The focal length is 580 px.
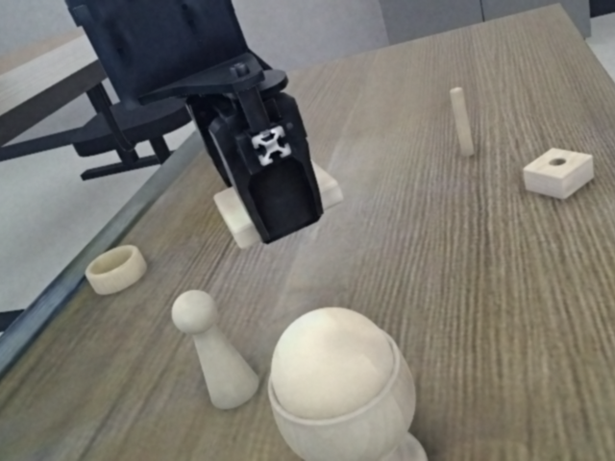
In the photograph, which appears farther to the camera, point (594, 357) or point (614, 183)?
point (614, 183)

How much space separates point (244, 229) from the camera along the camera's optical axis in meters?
0.215

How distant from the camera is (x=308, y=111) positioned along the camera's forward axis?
0.631m

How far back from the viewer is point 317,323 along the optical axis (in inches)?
7.17

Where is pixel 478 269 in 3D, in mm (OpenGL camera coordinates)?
(91, -21, -305)

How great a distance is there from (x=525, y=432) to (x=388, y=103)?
41.5 centimetres

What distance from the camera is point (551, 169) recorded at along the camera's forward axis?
0.337 meters

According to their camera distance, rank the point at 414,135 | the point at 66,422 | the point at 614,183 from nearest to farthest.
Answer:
the point at 66,422 < the point at 614,183 < the point at 414,135

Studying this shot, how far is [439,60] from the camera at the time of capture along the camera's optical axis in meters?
0.643

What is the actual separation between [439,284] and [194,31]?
18.3cm

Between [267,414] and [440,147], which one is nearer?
[267,414]

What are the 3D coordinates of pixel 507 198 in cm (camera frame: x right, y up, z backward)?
(12.5, 2.0, -35.5)

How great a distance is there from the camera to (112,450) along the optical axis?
0.276m

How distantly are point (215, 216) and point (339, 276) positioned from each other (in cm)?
16.4

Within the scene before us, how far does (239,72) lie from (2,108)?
295mm

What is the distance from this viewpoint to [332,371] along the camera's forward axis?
0.172m

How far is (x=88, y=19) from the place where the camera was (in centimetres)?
18.0
